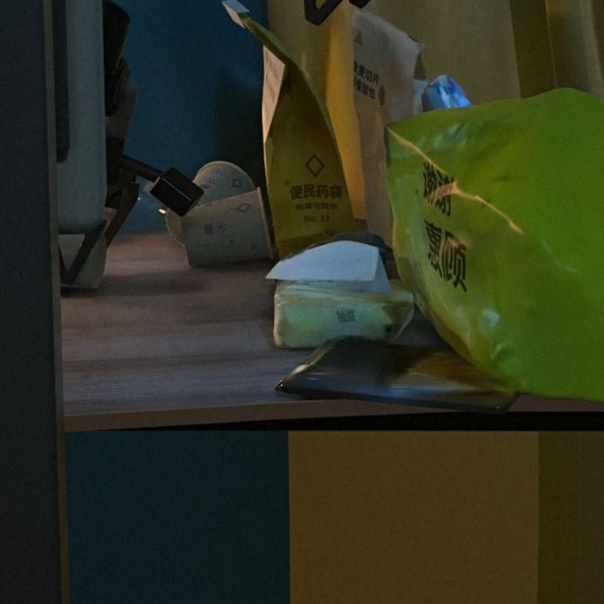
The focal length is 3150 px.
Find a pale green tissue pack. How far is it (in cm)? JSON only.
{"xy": [327, 285], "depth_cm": 287.8}
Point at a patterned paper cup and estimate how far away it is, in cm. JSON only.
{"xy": [235, 239], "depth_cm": 309.0}
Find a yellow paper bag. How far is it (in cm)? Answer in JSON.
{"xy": [302, 171], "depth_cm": 304.7}
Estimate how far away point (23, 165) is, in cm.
245.7
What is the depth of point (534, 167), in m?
2.665
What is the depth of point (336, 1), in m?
2.755
